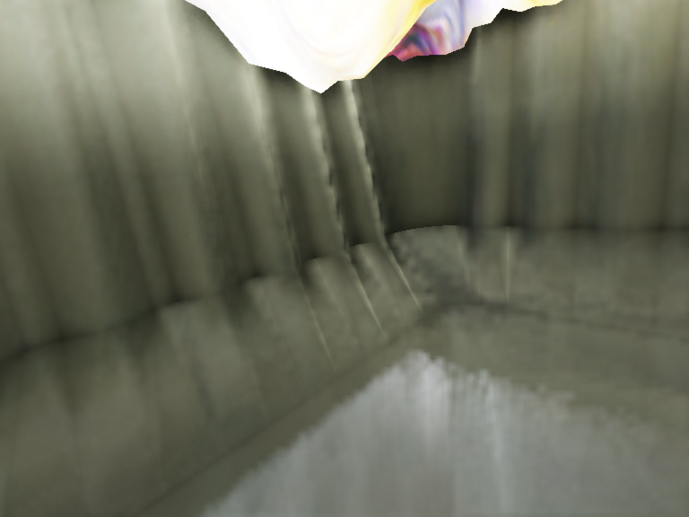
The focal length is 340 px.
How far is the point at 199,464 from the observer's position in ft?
0.080

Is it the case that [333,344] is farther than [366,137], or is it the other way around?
[366,137]

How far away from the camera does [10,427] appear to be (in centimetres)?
2.2

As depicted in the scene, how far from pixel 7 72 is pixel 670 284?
2.60 inches

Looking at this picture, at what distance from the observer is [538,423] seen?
2.5cm

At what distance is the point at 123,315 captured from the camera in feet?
0.098

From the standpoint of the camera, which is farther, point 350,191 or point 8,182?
point 350,191

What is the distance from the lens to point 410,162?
0.062 m

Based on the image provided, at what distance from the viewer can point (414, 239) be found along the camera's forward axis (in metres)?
0.059

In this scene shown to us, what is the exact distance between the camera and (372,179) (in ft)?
0.189

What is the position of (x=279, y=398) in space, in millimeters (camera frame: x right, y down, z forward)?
(-6, 12, 30)

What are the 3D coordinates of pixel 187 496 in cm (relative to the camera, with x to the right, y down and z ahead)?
(-1.0, 1.5, 2.2)

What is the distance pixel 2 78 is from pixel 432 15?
54 millimetres

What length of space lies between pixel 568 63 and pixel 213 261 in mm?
55

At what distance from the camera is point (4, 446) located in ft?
0.071

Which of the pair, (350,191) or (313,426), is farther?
(350,191)

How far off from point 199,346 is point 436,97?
57 millimetres

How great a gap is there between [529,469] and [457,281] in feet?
0.105

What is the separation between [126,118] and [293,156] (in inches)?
0.77

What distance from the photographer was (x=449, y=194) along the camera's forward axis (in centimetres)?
6.1

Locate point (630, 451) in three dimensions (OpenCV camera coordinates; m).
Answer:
(0.018, 0.012, 0.022)
